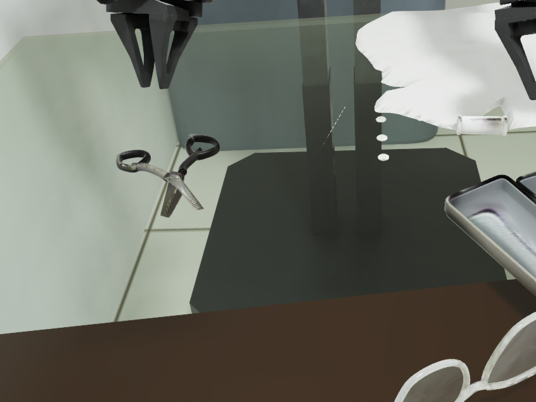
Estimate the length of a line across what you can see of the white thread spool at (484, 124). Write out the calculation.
Physical size ≈ 5.0 cm
Edge pixels: (456, 124), (507, 125)
Size in the image = √((507 − 456)² + (125 − 124)²) = 51 px
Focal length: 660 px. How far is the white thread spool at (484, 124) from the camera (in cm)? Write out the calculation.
Distance = focal length × physical size ÷ size in the image = 660 × 5.0 ÷ 51 = 64.7 cm
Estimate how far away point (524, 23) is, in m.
0.596
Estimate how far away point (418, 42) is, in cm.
88.8
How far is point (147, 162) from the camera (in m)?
0.723
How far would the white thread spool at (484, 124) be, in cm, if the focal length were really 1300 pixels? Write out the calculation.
Distance = focal length × physical size ÷ size in the image = 1300 × 5.0 ÷ 51 = 127.5 cm
